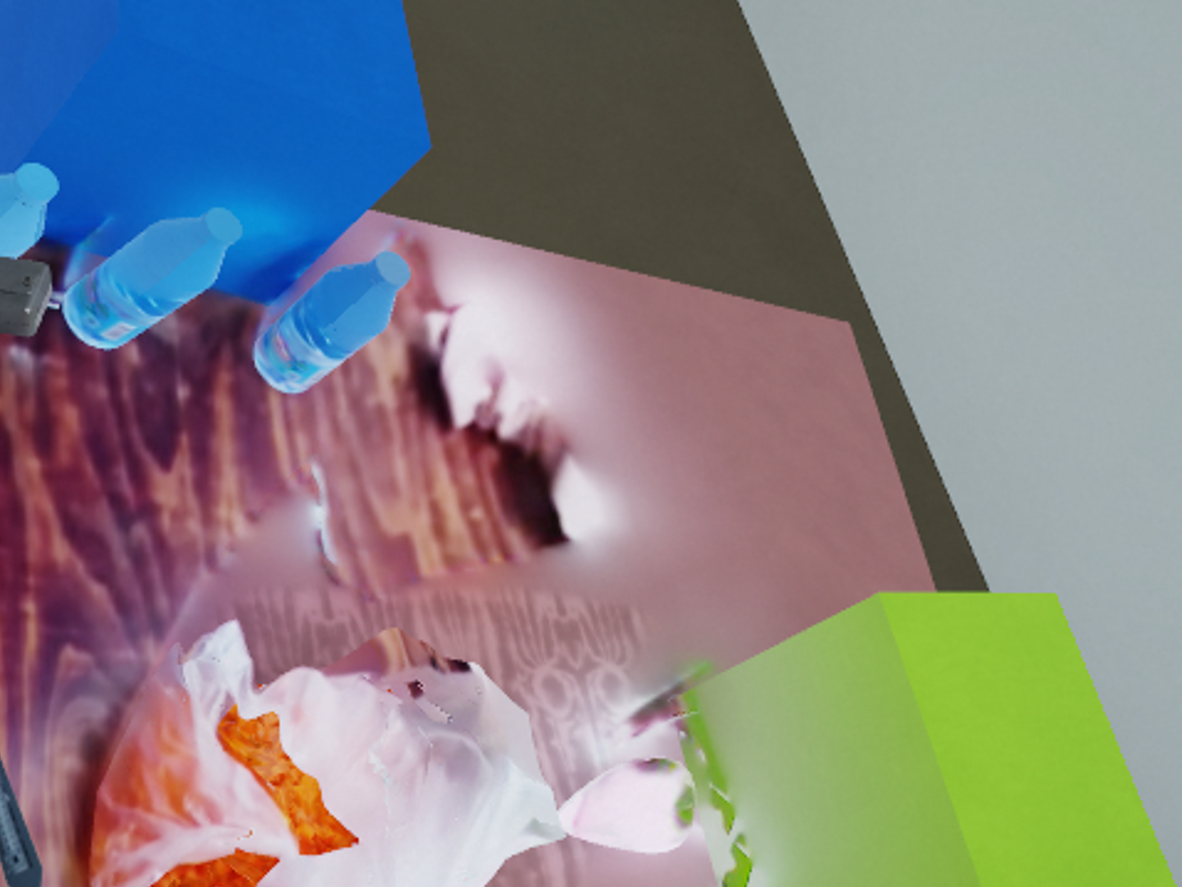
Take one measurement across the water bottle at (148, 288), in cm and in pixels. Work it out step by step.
Physical size ~ 6.0 cm
Edges: (119, 249), (167, 313)
Size in the image = sqrt((167 - 119)**2 + (313 - 249)**2) = 80 px
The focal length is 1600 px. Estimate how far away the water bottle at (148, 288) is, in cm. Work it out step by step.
Depth = focal length * physical size / size in the image = 1600 * 6.0 / 80 = 120.0 cm
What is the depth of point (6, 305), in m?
0.96
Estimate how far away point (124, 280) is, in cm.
117.8
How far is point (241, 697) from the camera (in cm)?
102.7
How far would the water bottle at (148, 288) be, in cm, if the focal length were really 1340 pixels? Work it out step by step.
Depth = focal length * physical size / size in the image = 1340 * 6.0 / 80 = 100.5 cm
